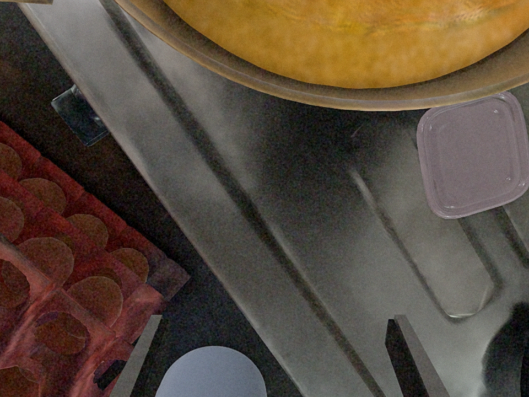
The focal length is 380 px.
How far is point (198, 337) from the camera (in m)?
0.388
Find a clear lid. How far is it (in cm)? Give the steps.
Position in the image: (465, 179)
Edge pixels: (421, 168), (528, 143)
Size in pixels = √((528 - 421)² + (168 - 143)²) = 110 px
Physical size ≈ 7.8 cm
Distance = focal length · physical size / size in pixels = 380 · 7.8 / 110 = 26.9 cm
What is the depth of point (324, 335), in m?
0.275
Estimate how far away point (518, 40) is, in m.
0.188
